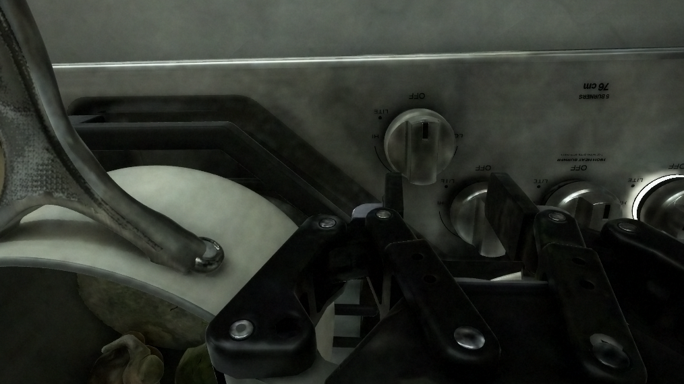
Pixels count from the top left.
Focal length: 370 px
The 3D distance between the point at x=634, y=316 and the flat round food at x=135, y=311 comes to 29.3 cm.
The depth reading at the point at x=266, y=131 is 27.3 cm.
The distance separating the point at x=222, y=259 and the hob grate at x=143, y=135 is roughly 12.3 cm.
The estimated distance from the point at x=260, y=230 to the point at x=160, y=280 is 6.0 cm.
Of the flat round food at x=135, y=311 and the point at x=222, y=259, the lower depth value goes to the point at x=222, y=259.
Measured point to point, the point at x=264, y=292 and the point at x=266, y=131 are 19.7 cm apart.
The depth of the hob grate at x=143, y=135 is 22.4 cm.
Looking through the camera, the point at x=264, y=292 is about 9.3 cm away.
